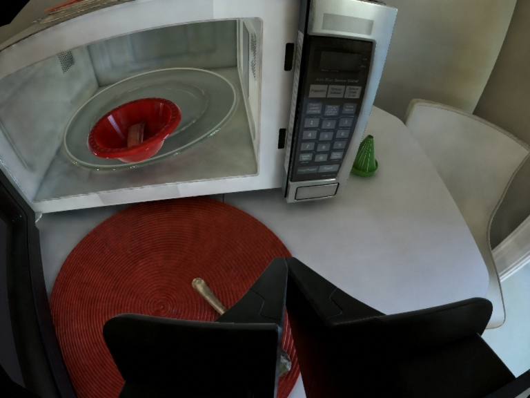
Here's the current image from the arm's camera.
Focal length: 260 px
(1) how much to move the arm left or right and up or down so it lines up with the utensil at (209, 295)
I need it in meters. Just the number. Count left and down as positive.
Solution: [+0.075, +0.139]
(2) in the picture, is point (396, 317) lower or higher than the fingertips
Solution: lower
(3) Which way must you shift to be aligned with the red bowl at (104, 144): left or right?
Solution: left
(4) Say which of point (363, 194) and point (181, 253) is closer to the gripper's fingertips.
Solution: point (181, 253)
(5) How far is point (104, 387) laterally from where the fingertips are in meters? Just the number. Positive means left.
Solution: +0.199
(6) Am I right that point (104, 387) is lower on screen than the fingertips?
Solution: yes
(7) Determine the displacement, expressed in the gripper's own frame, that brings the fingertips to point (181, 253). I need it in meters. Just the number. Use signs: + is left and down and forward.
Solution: [+0.120, +0.107, +0.216]
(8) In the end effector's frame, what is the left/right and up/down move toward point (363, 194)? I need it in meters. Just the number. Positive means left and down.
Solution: [-0.167, +0.049]
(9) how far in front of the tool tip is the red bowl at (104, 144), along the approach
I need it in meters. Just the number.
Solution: 0.251
